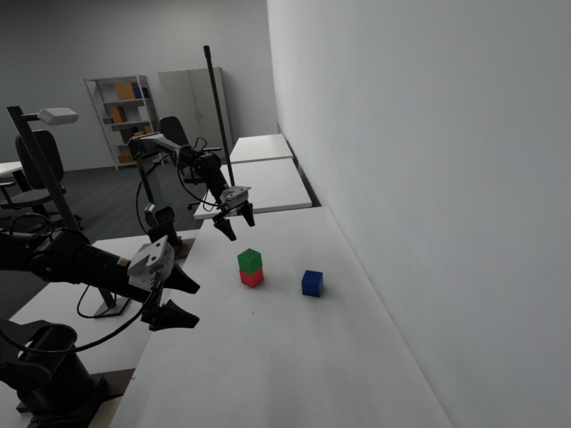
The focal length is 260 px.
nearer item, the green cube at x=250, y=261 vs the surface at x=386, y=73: the surface at x=386, y=73
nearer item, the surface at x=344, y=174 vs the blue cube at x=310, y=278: the blue cube at x=310, y=278
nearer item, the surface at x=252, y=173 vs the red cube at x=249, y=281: the red cube at x=249, y=281
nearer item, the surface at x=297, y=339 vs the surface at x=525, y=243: the surface at x=525, y=243
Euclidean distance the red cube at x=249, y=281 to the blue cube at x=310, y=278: 18 cm
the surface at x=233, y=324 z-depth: 66 cm
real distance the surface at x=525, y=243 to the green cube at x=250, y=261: 60 cm
